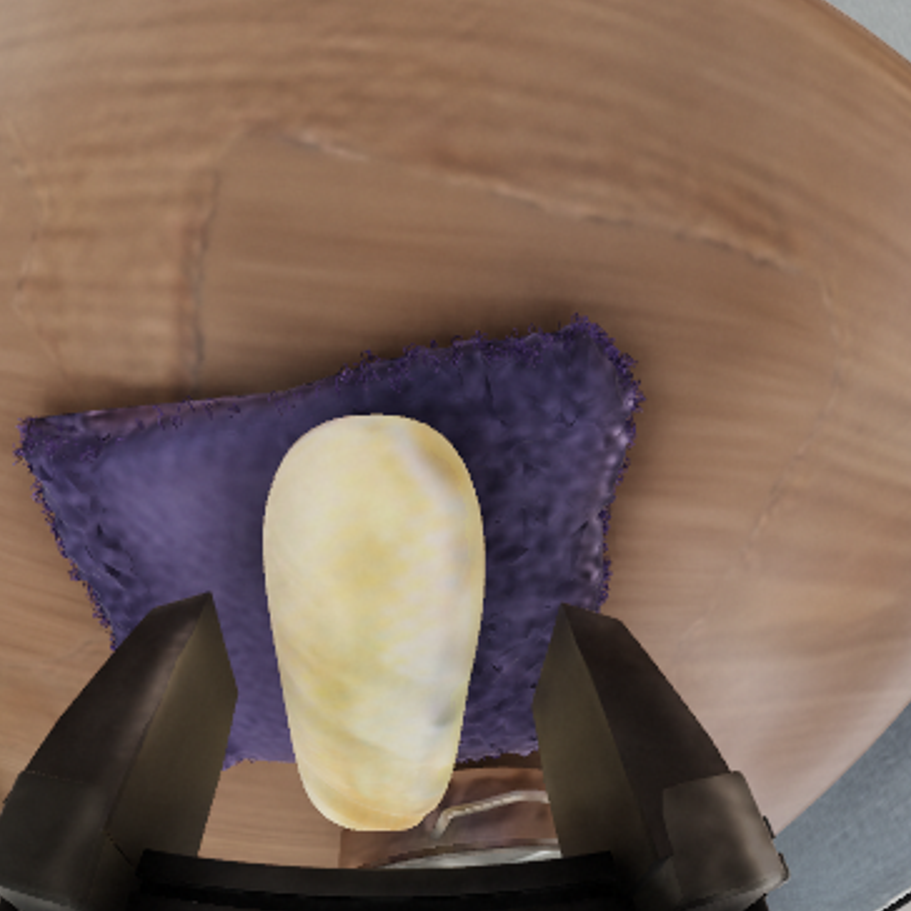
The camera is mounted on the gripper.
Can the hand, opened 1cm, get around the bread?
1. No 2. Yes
1
